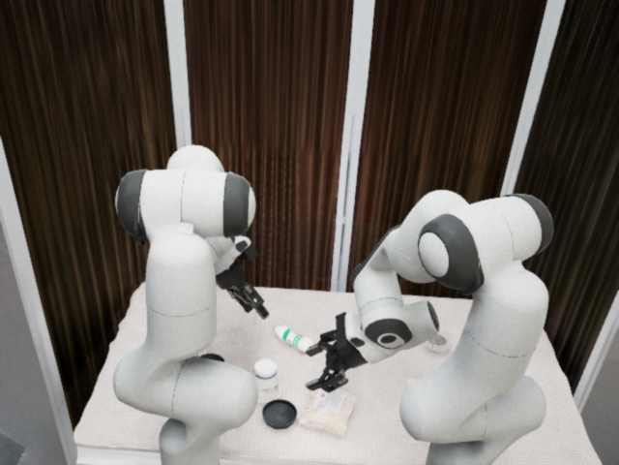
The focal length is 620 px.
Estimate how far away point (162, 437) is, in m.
1.11
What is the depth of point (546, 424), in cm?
148.6
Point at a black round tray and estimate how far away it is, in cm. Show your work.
Position in the image: (280, 418)
Edge pixels: (262, 414), (296, 414)
Apparent span = 296 − 262 = 34 px
Physical span ≈ 8.2 cm
Distance = focal length × physical span ÷ apparent span = 620 × 8.2 ÷ 34 = 149.5 cm
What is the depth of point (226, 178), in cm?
96.4
